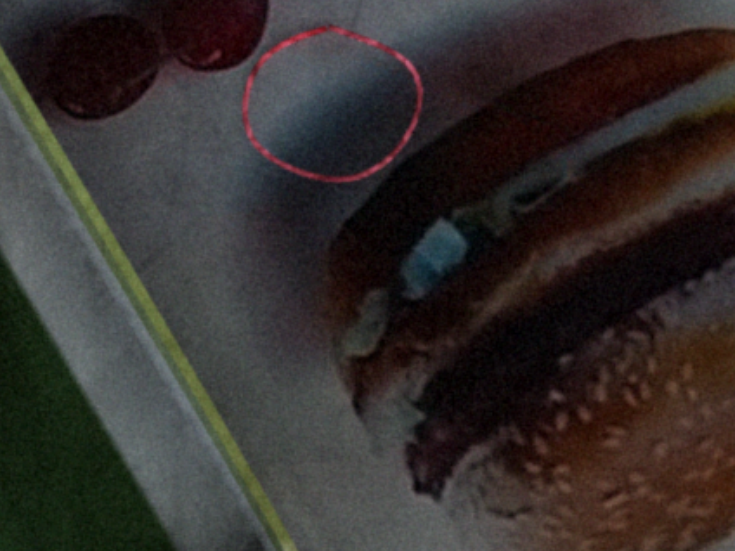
**distance from the surface at [132, 326] to the surface at [463, 503]? Use centimeters. Round it.**
Around 6 cm

**Estimate the distance from the camera to the surface at [465, 262]. Use centimeters. Round it.**
Around 53 cm

**Could you estimate how far the surface at [397, 151] is from the camera? Use centimeters. Round it.**
Around 54 cm

**How far from the surface at [397, 151] is the surface at [174, 75]? Use centimeters. Round it.**
Around 4 cm

**what is distance between the surface at [536, 257] and the surface at [234, 343]
Use centimeters. Round it.**
Around 5 cm

